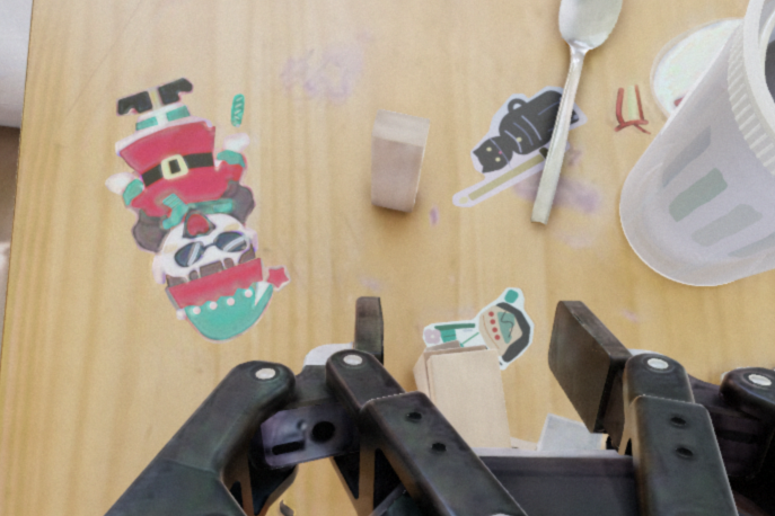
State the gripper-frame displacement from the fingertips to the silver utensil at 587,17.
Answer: right 10.7 cm / up 9.5 cm / forward 24.0 cm
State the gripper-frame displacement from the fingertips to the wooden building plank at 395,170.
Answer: left 1.4 cm / up 2.2 cm / forward 13.3 cm
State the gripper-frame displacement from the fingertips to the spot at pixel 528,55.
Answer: right 7.1 cm / up 7.4 cm / forward 23.0 cm
